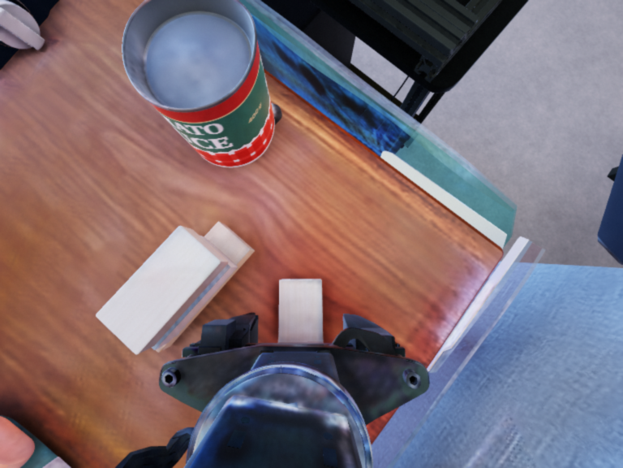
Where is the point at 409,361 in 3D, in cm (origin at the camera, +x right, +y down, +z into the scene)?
(3.8, 4.9, 10.0)

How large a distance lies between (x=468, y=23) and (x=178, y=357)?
1.148ft

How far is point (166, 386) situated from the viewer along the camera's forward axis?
0.316 ft

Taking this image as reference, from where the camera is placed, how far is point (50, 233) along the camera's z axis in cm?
19.5

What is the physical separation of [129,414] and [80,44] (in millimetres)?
292

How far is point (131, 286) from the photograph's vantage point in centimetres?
13.2

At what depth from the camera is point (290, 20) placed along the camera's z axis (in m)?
0.466

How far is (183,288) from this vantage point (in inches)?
5.22

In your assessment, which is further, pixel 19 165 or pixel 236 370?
pixel 19 165

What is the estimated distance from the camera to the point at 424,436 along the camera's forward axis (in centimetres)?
32.3

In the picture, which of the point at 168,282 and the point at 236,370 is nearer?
the point at 236,370

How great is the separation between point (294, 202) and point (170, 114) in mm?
96

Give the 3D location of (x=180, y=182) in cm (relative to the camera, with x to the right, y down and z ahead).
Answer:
(-10.1, -4.0, 20.1)

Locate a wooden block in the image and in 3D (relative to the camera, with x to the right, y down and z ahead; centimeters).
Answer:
(296, 292), at (-1.0, 4.0, 17.8)

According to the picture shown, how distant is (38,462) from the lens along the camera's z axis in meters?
0.159

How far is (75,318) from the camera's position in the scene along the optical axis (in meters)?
0.188

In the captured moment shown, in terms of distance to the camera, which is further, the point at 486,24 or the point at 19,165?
the point at 486,24

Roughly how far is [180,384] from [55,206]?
192mm
